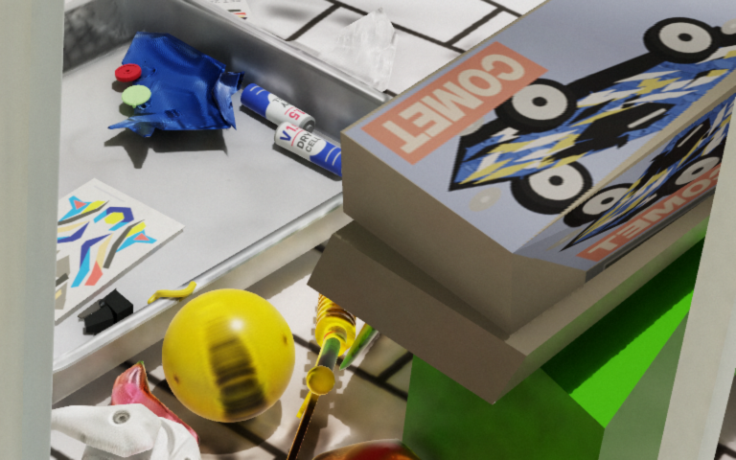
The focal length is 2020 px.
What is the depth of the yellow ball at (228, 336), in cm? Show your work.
True size ≈ 6.2 cm
Endpoints: (228, 288), (228, 422)
Size in pixels = 422 − 288 = 134 px
Depth = focal length × true size ÷ size in pixels = 2020 × 6.2 ÷ 134 = 93.5 cm
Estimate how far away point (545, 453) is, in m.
0.85
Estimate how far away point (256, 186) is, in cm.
111.1
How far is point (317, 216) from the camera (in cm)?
102.9
